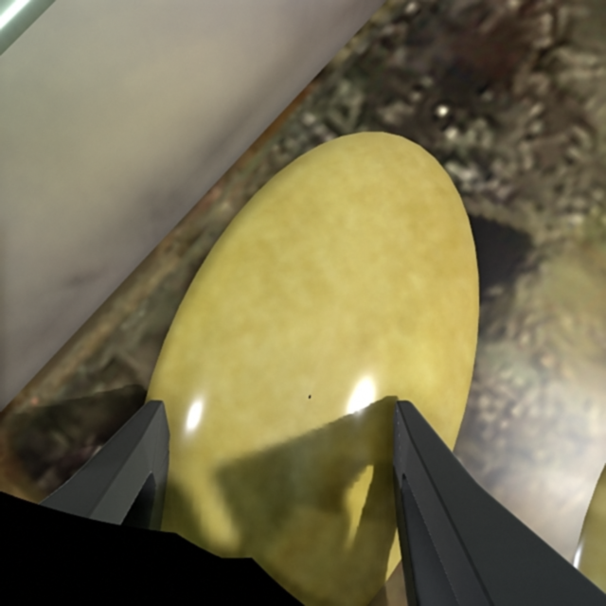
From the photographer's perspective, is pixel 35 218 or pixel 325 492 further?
pixel 325 492

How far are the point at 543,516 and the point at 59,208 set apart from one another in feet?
0.400

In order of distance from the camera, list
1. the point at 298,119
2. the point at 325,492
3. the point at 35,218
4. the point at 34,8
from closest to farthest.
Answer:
the point at 34,8 < the point at 35,218 < the point at 325,492 < the point at 298,119

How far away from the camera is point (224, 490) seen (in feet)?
0.415

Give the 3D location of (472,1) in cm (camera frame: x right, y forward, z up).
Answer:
(4.3, 15.1, 7.6)

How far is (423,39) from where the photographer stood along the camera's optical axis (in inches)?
5.90

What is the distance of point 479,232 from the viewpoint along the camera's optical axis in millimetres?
144

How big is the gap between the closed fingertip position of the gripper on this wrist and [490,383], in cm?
5.0

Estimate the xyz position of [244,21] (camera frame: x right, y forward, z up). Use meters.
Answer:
(-0.011, 0.110, 0.051)

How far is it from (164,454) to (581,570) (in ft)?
0.317

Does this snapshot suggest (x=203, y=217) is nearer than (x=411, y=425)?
No

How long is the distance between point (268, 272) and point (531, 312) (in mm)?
63

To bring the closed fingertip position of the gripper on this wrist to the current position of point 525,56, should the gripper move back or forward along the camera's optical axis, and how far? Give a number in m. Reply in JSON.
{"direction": "forward", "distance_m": 0.019}

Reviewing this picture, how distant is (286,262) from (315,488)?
0.160 ft

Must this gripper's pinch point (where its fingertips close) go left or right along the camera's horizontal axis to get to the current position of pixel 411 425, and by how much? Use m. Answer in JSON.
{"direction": "right", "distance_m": 0.025}

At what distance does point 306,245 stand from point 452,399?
4.8cm

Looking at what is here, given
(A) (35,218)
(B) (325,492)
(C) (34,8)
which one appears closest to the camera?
(C) (34,8)

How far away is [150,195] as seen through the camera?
125mm

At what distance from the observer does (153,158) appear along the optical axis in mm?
117

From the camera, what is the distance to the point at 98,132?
9.9cm

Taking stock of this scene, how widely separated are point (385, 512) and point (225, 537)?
35 mm

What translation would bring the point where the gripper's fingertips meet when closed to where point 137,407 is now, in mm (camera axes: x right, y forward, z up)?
(-33, 9, 1)

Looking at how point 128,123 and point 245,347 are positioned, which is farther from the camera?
point 245,347

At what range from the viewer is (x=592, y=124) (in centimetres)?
14.8

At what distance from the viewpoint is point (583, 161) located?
5.77 inches

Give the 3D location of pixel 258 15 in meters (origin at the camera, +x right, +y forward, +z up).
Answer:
(-0.008, 0.112, 0.053)

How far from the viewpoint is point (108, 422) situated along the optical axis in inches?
5.47
